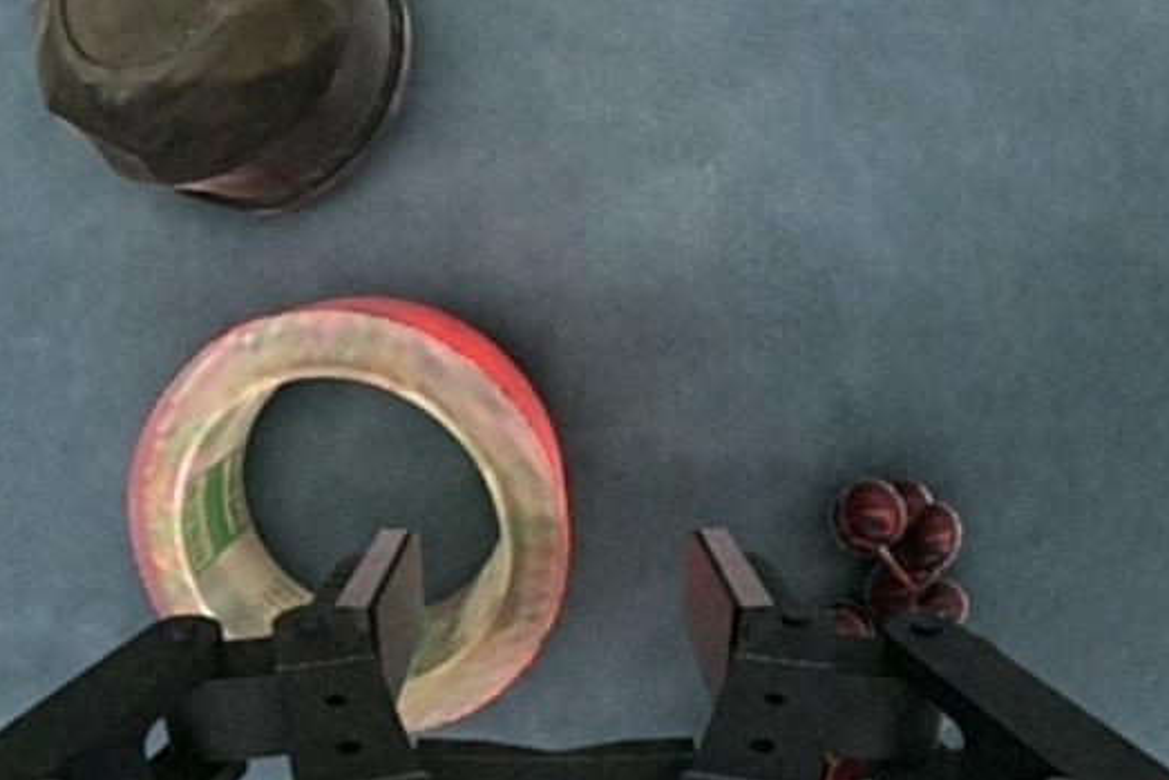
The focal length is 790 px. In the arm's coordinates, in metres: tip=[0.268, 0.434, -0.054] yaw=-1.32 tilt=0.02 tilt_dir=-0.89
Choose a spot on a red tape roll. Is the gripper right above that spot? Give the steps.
Red tape roll: pixel (492, 398)
Where the gripper would land: (552, 544)
Error right in the image ≈ -0.012 m
Error up in the image ≈ 0.032 m
Image right, in the arm's axes = (cos(yaw), sin(yaw)) = (cos(-1.32), sin(-1.32)) = (0.248, -0.969)
Image up, in the arm's axes = (-sin(yaw), cos(yaw)) = (0.969, 0.248)
Move = error right * image right + error up * image up = -0.012 * (0.248, -0.969) + 0.032 * (0.969, 0.248) = (0.028, 0.020) m
Target = tip + move = (0.268, 0.434) + (0.028, 0.020) = (0.296, 0.454) m
Length of the move = sqrt(0.028^2 + 0.020^2) = 0.034 m
Lined up (within 0.02 m)? 0.034 >= 0.02, so no
